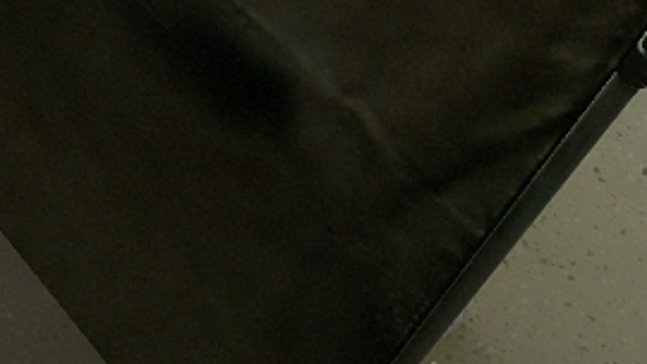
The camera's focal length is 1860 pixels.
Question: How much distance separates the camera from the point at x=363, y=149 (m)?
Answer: 1.52 meters

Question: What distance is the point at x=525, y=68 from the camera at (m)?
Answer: 1.39 meters

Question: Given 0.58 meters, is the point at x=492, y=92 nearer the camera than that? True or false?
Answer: False

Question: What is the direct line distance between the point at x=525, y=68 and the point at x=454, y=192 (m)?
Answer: 0.15 meters

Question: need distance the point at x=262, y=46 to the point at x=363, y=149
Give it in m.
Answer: 0.12 meters

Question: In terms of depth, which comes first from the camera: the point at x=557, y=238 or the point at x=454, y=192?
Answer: The point at x=454, y=192

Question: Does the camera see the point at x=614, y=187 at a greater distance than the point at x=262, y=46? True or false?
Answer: True

